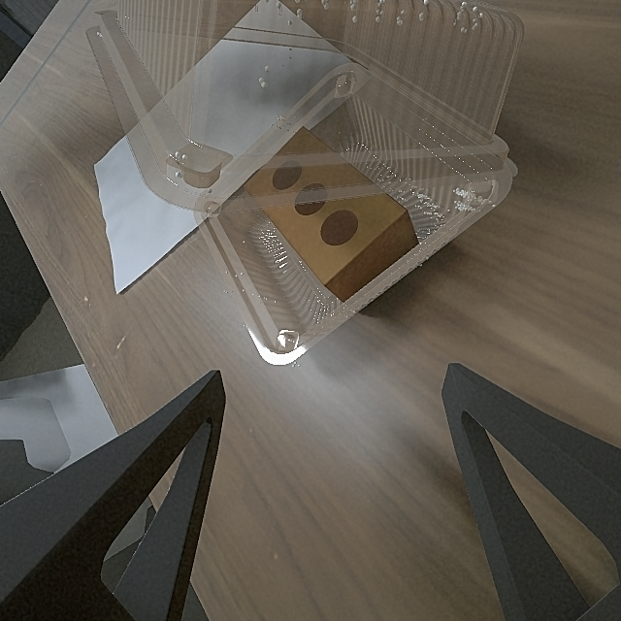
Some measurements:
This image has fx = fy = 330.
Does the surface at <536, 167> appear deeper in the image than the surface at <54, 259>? no
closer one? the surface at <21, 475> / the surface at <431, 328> the surface at <431, 328>
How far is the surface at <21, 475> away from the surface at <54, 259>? 11.6 inches
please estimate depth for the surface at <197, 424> 3.5 inches
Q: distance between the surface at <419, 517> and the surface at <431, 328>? 3.5 inches
